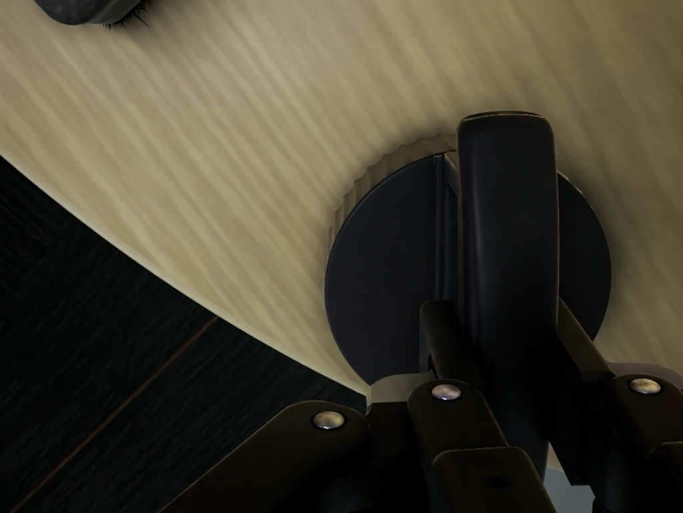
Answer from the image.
The depth of the spot at pixel <377, 235> is 187 millimetres.
From the viewpoint of this photo, the spot at pixel <47, 445> is 1036 millimetres away.
Relative to the spot at pixel <511, 296>, the spot at pixel <559, 78> is further back by 55 millimetres.
The range from the camera to the spot at pixel <290, 111> is 203 millimetres.
The estimated depth of the spot at pixel <563, 94> from the camera is 200 millimetres.
The scene depth at the spot at pixel <111, 366> is 997 millimetres.
